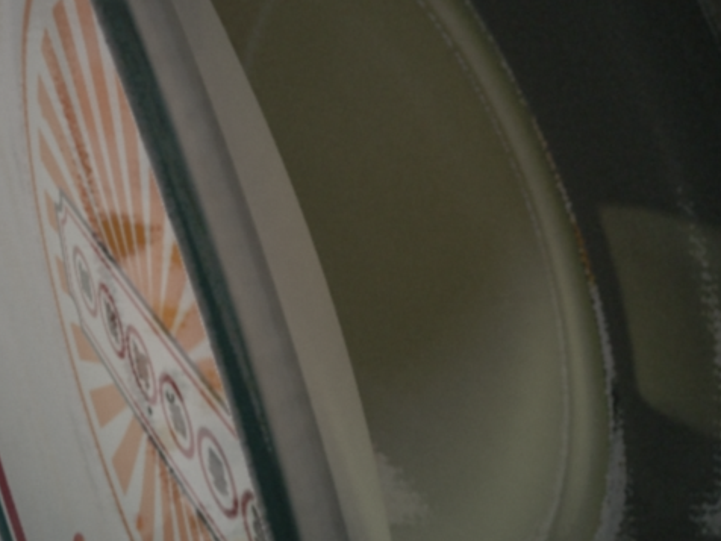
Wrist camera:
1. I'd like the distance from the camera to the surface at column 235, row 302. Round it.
I'd estimate 0.06 m.
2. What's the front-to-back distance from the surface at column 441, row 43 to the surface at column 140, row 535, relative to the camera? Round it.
0.07 m behind.
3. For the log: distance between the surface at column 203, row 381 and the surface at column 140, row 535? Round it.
approx 0.08 m
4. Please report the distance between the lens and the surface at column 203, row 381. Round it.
0.14 m.
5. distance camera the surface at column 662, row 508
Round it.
It's about 0.12 m away.
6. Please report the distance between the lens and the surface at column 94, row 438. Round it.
Depth: 0.21 m.
